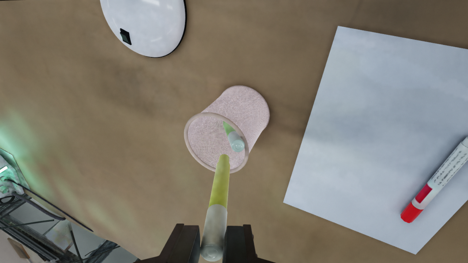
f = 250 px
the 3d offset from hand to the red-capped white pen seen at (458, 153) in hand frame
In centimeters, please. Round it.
right: 27 centimeters / up: 4 centimeters / forward: 12 centimeters
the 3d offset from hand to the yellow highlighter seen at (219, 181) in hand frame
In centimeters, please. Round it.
right: 0 centimeters / up: 3 centimeters / forward: 5 centimeters
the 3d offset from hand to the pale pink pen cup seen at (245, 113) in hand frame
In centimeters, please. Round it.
right: 3 centimeters / up: 9 centimeters / forward: 15 centimeters
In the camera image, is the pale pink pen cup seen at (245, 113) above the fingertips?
yes
